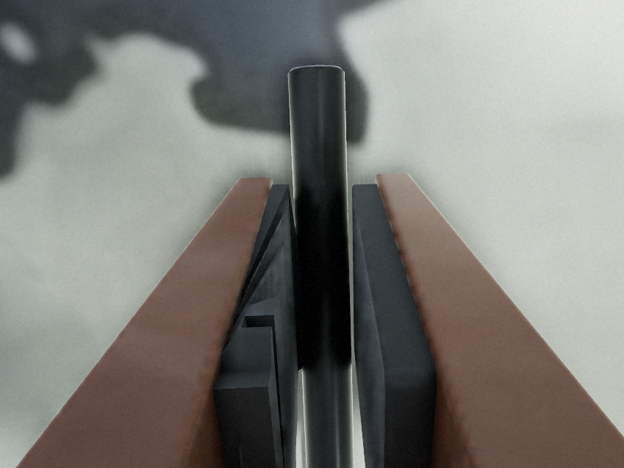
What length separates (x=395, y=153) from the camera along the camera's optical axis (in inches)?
2.82

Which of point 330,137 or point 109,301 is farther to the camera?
point 109,301

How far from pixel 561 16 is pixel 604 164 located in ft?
0.074

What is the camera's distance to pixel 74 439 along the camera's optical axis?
0.024m

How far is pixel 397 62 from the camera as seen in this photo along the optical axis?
0.069 meters

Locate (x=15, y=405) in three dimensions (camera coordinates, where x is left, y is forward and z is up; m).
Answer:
(0.050, 0.084, -0.029)

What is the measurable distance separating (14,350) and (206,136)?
1.90 inches

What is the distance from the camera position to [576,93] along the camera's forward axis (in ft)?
0.224

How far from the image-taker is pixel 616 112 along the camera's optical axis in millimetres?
69

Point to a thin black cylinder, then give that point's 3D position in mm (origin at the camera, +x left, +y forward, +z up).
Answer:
[321, 279], at (-1, 61, -6)

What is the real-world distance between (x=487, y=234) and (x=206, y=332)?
0.055 metres

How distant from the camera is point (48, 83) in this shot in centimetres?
7.2

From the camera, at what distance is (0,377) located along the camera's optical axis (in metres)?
0.083

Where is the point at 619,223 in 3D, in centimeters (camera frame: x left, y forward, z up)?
(-4.8, 7.2, 0.2)

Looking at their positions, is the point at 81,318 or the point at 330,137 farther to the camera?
the point at 81,318

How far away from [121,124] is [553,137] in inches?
2.52

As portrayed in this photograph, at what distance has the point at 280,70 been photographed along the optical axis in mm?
70
